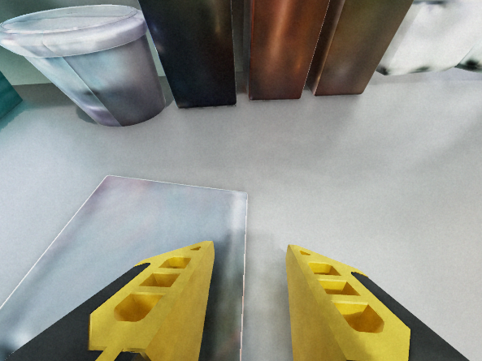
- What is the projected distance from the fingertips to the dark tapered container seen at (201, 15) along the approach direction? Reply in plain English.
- About 6.5 inches.
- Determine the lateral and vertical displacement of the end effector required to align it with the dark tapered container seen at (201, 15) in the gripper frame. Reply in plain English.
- Aligning the claw with the dark tapered container seen at (201, 15) in the end effector's frame takes 2.3 inches to the left and 6.2 inches up.
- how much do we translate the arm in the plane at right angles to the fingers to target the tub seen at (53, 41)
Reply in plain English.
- Move 6.6 inches to the left and 4.8 inches up to align with the tub seen at (53, 41).
